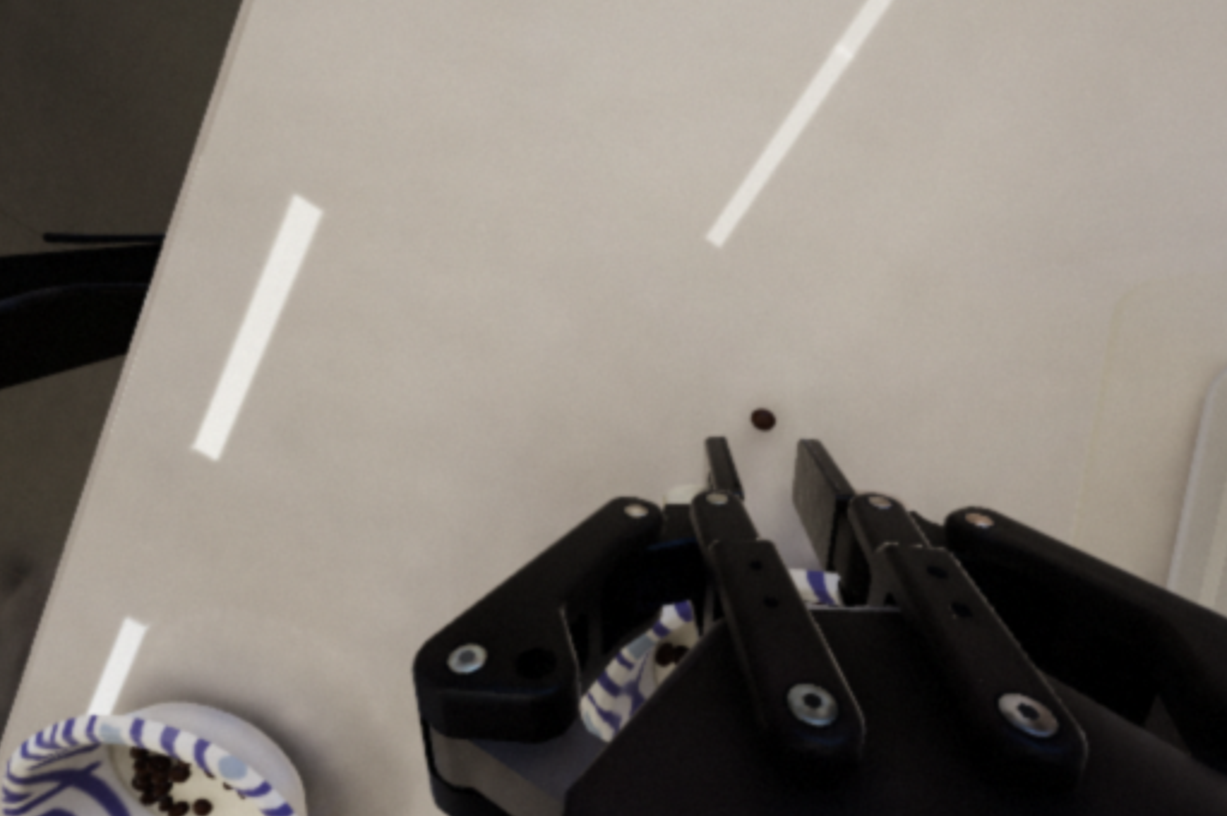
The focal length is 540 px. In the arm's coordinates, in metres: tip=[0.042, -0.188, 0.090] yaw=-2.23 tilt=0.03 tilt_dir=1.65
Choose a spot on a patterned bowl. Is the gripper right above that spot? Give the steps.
Patterned bowl: at (70, 805)
Going straight down, the gripper lands at: (744, 422)
Offset right in the image ≈ -0.319 m
Offset up in the image ≈ -0.203 m
Image right, in the arm's axes = (cos(yaw), sin(yaw)) = (cos(-2.23), sin(-2.23)) = (-0.612, -0.790)
Image up, in the arm's axes = (-sin(yaw), cos(yaw)) = (0.790, -0.612)
Move = offset right × image right + offset up × image up = -0.319 × (-0.612, -0.790) + (-0.203) × (0.790, -0.612) = (0.035, 0.376) m
New position = tip + move = (0.042, -0.188) + (0.035, 0.376) = (0.077, 0.188) m
Distance to move = √(0.035² + 0.376²) = 0.378 m
Lined up (within 0.02 m)? 0.378 ≥ 0.02, so no
